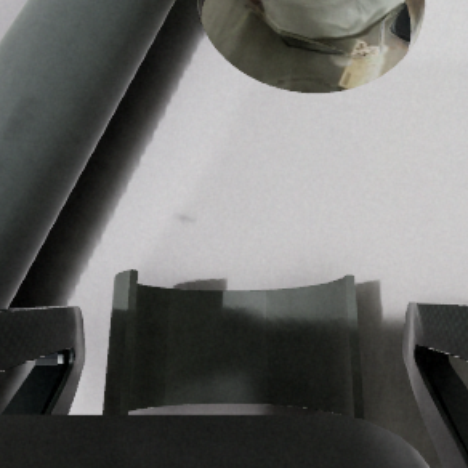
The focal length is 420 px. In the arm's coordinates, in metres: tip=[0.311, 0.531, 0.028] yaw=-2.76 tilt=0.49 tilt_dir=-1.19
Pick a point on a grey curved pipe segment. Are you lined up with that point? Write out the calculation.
Grey curved pipe segment: pixel (172, 348)
Where the gripper would land: (247, 339)
Error right in the picture ~ -0.019 m
Error up in the picture ~ -0.002 m
Picture right, in the arm's axes = (cos(yaw), sin(yaw)) = (cos(-2.76), sin(-2.76)) = (-0.928, -0.372)
Picture up, in the arm's axes = (-sin(yaw), cos(yaw)) = (0.372, -0.928)
Move = error right * picture right + error up * picture up = -0.019 * (-0.928, -0.372) + (-0.002) * (0.372, -0.928) = (0.017, 0.009) m
Target = tip + move = (0.311, 0.531) + (0.017, 0.009) = (0.328, 0.540) m
Distance to move = sqrt(0.017**2 + 0.009**2) = 0.019 m
Lined up (within 0.02 m)? 0.019 < 0.02, so yes
